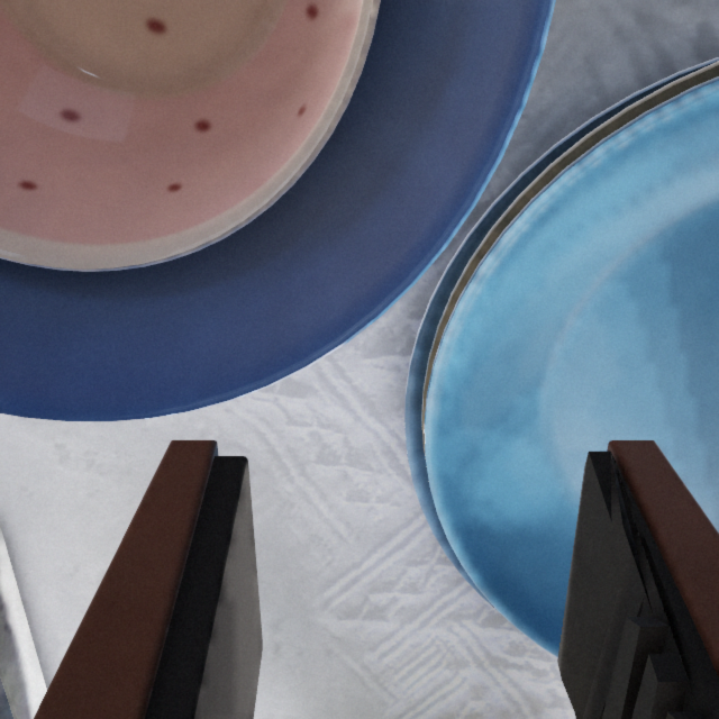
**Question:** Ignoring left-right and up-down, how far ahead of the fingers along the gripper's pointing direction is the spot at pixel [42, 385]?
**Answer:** ~7.4 cm.

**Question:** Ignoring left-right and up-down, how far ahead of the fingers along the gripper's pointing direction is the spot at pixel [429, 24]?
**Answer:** ~10.4 cm.

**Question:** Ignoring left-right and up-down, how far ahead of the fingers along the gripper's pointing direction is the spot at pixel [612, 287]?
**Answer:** ~12.9 cm.

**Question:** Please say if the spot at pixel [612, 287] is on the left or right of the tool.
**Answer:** Right.

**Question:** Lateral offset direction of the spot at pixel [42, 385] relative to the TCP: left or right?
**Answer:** Left.

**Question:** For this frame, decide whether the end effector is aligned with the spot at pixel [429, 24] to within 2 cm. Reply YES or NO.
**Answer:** NO.

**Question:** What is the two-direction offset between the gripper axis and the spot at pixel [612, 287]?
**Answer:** 5.9 cm right, 2.7 cm down.

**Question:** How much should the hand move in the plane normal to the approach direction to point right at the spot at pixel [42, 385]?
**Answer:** 6.6 cm left, 2.4 cm down.

